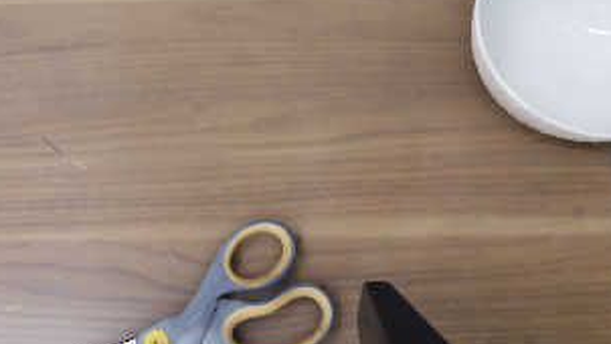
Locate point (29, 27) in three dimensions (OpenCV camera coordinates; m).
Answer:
(-0.198, -0.104, 0.427)

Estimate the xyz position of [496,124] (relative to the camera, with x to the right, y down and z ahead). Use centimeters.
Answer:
(12.5, -3.2, 44.3)

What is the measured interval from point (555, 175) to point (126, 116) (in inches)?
11.27

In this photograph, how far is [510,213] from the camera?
1.395 ft

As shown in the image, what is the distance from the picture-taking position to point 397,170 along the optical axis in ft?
1.395

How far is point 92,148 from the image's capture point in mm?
406

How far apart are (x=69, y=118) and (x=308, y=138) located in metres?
0.163

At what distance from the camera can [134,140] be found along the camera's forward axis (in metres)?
0.411

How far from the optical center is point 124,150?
0.408 meters

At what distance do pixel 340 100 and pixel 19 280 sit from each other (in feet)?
0.797

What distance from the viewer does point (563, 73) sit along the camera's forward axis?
0.451m

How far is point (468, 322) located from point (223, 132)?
0.640ft

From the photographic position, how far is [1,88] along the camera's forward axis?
412 millimetres

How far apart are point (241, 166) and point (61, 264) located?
13.2 cm

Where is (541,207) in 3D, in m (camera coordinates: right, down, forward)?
(0.148, 0.023, 0.429)

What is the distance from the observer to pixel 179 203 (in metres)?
0.402

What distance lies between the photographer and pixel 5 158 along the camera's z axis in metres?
0.397

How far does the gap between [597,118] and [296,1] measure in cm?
21.2
